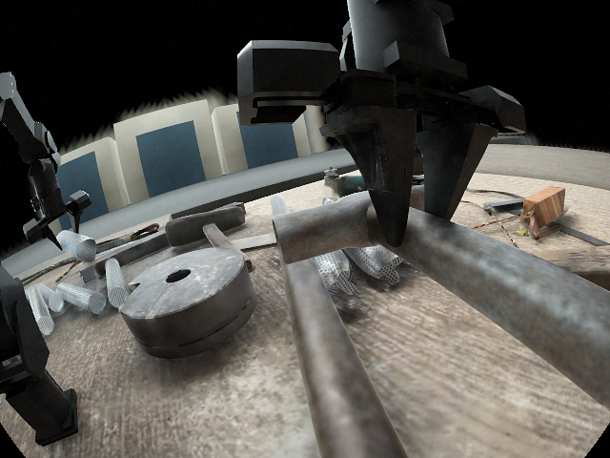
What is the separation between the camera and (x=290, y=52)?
76 mm

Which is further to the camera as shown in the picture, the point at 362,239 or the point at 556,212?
the point at 556,212

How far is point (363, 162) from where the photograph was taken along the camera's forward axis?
13.1cm

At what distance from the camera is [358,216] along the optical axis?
16.5cm

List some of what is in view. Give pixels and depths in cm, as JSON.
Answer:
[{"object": "wooden mallet", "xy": [176, 230], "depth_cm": 58.2}, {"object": "thick grey metal disc", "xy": [172, 309], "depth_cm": 21.2}, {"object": "silver perforated metal tube", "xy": [84, 244], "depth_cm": 40.4}]

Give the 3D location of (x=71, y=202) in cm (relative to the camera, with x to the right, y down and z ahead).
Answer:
(-53.6, -6.0, 38.9)

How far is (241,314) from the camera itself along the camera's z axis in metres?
0.27

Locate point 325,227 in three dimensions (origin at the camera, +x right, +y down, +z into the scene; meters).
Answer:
(0.013, -0.001, 0.163)

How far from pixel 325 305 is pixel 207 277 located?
148 millimetres

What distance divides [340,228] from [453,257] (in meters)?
0.08

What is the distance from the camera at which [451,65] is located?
0.307 ft

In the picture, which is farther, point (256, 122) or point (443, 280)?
point (256, 122)

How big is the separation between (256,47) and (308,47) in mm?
20

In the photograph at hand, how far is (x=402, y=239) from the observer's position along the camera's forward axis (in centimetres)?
13.1

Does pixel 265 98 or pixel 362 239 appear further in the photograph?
pixel 362 239

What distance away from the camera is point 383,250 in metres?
0.29

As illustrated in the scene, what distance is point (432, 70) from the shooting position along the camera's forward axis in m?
0.10

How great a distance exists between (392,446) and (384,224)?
119 millimetres
